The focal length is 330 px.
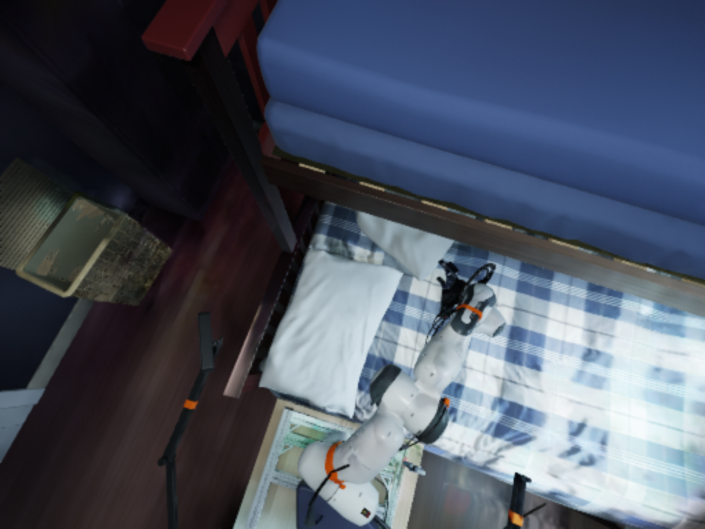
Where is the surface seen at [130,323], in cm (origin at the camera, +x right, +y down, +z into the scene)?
(-141.7, 37.3, 208.5)

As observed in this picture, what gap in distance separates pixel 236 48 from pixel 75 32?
0.89m

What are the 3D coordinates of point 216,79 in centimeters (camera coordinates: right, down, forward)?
(-22.1, -30.2, 53.4)

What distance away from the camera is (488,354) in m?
1.44

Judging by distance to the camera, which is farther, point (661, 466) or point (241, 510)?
point (661, 466)

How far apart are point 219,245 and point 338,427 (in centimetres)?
150.4

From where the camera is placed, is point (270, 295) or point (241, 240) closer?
point (270, 295)

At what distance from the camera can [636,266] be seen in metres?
0.72

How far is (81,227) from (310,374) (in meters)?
1.55

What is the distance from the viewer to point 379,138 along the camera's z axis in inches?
25.03

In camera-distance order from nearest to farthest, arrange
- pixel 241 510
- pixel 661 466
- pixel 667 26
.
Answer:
pixel 667 26
pixel 241 510
pixel 661 466

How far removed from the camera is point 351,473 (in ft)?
2.68

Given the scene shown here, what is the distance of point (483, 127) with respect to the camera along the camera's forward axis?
543mm

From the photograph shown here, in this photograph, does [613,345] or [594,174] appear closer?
[594,174]

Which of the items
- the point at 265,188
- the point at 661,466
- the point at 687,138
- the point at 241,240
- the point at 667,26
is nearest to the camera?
the point at 687,138

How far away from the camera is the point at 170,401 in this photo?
1.96 m

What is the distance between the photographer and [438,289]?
149.5 centimetres

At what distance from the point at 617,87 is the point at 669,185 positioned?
7.05 inches

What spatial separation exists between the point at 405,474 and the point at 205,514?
126.3 cm

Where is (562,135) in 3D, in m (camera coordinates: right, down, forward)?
(0.332, -0.204, 0.518)

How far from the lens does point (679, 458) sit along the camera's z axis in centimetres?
132.3

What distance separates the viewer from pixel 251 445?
6.226 ft

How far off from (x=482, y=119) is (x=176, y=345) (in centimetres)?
214.0
